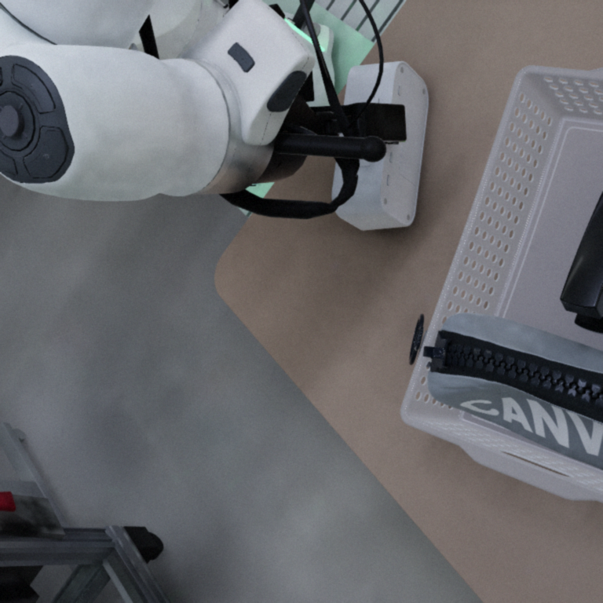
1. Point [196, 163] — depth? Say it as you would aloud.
Five hundred sixty millimetres.
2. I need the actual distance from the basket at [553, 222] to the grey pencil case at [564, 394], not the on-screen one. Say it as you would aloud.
One hundred eighty-one millimetres.
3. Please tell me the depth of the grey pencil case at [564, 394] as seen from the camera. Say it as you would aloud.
Five hundred eighty-nine millimetres.
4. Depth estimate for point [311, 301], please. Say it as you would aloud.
Eight hundred forty-six millimetres.
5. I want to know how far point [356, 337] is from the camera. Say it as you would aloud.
Eight hundred seven millimetres.
